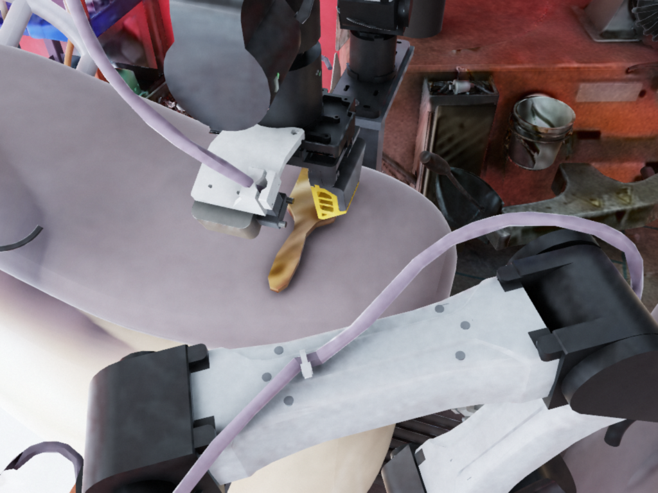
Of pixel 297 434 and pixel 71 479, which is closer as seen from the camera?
pixel 297 434

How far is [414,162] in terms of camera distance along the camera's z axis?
55.94 inches

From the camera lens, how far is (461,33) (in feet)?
4.481

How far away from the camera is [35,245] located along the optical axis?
57.9 cm

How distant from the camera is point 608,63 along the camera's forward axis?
4.179 ft

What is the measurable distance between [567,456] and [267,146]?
0.739 metres

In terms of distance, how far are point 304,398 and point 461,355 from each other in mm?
87

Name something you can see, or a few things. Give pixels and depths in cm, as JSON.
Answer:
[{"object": "bucket", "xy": [552, 114], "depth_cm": 130.0}]

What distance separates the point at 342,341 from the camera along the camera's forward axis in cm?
31.4

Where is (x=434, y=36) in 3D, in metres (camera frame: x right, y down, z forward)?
(0.240, -0.482, 1.354)

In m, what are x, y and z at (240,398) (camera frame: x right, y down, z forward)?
(-0.047, 0.080, 0.312)

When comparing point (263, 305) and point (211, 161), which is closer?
point (211, 161)

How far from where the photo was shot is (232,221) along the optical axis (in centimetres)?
37.8

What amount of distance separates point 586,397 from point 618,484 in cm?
50.3

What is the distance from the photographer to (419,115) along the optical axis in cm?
134.3

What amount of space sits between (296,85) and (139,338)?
0.339m

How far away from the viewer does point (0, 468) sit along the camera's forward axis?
0.842 meters
